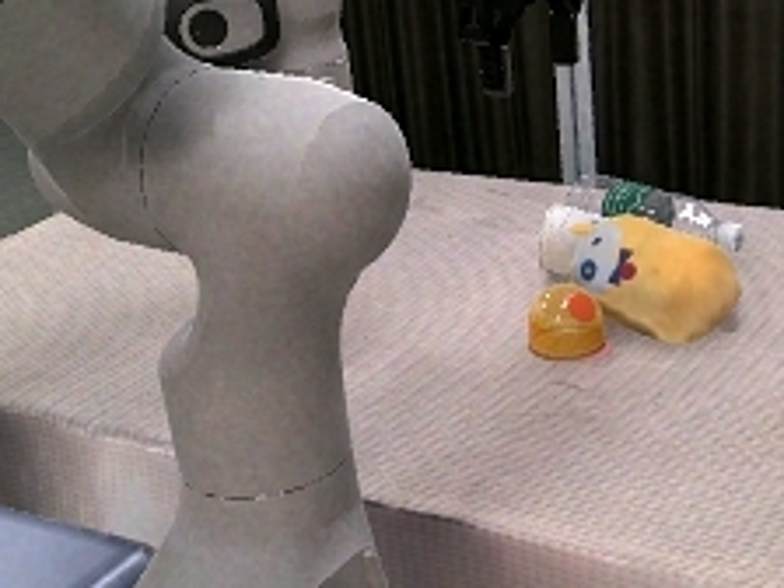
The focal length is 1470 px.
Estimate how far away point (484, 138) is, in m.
2.151
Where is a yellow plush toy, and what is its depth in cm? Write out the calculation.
Location: (666, 278)
Edges: (574, 252), (732, 307)
Size in the image = √((732 - 574)² + (307 - 252)²) = 167 px
Real size ≈ 16.0 cm
Distance from the camera = focal length × real size / size in the image = 1470 × 16.0 / 167 = 140.8 cm
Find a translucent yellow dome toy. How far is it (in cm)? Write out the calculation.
Location: (572, 334)
Edges: (570, 284), (570, 360)
Size in the image = 360 - 284 = 76 px
Real size ≈ 7.0 cm
Distance from the camera = focal length × real size / size in the image = 1470 × 7.0 / 76 = 135.4 cm
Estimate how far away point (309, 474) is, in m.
0.893
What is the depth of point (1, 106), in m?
0.720
